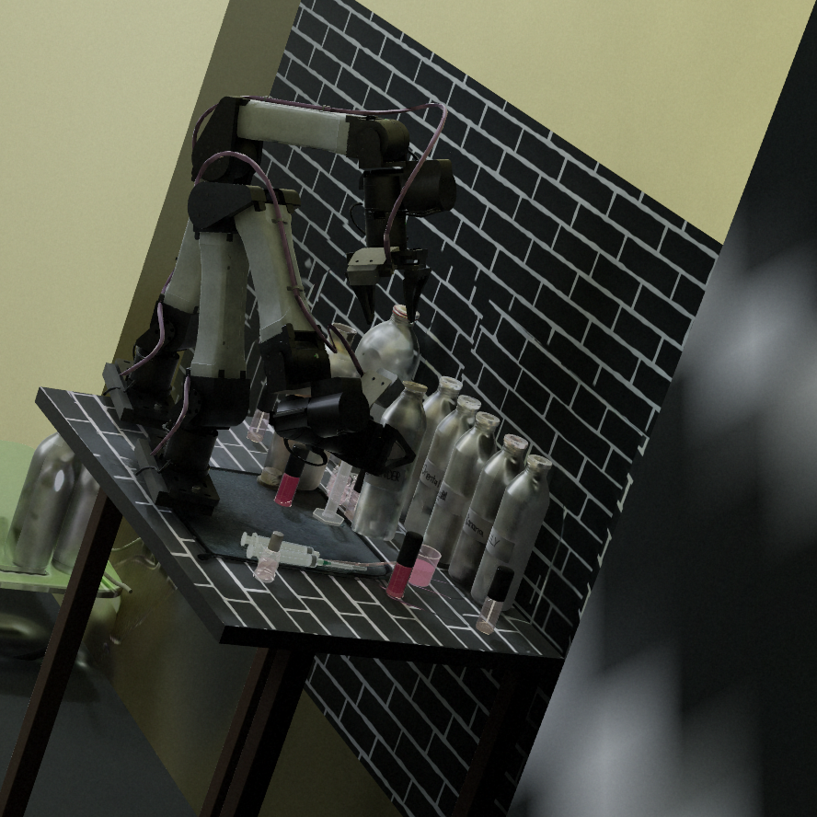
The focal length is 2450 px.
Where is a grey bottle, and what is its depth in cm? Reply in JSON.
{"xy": [38, 513], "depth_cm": 422.0}
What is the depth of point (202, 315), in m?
3.30
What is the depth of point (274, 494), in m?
3.48
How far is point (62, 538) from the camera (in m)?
4.31
